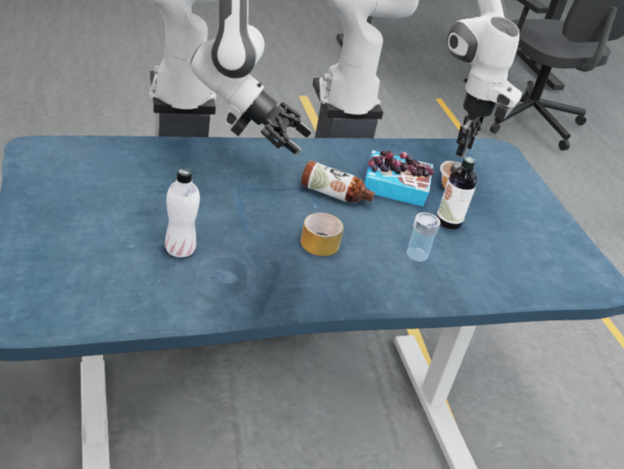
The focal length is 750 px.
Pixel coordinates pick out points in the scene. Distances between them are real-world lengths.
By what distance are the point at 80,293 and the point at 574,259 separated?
3.780 feet

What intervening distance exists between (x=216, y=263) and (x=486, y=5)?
2.999 feet

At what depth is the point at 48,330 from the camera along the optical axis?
4.526 ft

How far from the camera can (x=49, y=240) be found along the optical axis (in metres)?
1.57

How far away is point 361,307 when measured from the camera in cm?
156.2

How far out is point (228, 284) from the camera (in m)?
1.55

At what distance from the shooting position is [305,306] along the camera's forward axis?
1.54 m

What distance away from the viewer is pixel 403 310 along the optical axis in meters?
1.57

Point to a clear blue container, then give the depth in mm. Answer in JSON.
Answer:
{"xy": [422, 250], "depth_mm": 1691}

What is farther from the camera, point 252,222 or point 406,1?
point 406,1

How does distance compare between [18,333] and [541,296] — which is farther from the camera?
[541,296]

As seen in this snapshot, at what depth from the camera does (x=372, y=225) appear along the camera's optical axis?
1.80 m

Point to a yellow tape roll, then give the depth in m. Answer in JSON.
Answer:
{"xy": [316, 224], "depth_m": 1.723}

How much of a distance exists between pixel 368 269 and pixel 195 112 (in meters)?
0.74

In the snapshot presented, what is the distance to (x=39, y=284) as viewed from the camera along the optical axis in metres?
1.47

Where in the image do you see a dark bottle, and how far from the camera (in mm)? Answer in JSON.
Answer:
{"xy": [462, 188], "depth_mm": 1757}

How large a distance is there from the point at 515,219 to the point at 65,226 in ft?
3.61

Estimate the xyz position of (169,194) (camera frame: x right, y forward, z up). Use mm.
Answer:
(-288, 1508, 81)

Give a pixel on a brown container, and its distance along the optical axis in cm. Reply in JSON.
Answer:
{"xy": [343, 184], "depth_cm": 181.9}

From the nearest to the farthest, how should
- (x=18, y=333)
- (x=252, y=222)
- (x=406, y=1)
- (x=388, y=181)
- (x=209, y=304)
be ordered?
1. (x=18, y=333)
2. (x=209, y=304)
3. (x=252, y=222)
4. (x=388, y=181)
5. (x=406, y=1)

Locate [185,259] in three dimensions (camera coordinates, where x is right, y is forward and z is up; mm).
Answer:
(-272, 1595, -53)

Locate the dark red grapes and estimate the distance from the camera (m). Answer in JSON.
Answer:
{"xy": [389, 156], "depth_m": 1.884}
